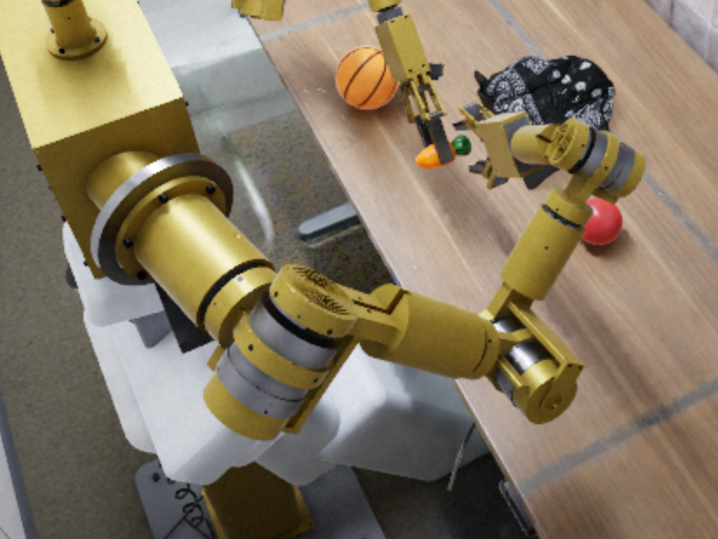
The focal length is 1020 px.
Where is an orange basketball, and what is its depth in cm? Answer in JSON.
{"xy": [372, 89], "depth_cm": 182.4}
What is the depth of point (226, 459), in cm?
151.2
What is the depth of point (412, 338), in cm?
109.5
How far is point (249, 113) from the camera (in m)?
3.110
